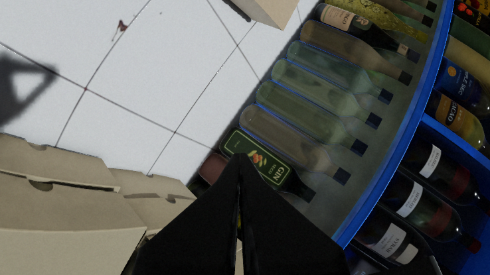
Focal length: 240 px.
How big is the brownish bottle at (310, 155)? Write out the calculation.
Physical size ≈ 28.9 cm
Edge pixels: (242, 111), (348, 180)
Apparent size = √((348 - 242)² + (180 - 111)²) = 126 px
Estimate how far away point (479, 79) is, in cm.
35.4
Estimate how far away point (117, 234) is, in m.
0.200
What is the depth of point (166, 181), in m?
0.448
